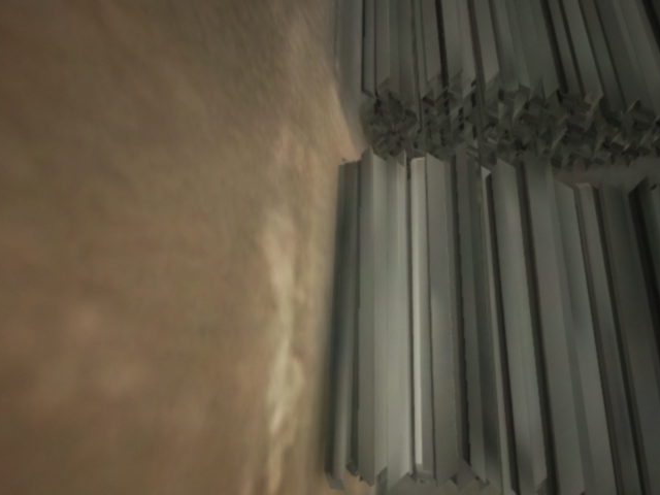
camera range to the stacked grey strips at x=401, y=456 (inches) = 10
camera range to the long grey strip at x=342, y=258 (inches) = 12
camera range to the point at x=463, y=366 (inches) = 10
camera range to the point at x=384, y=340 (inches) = 11
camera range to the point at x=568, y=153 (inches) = 16
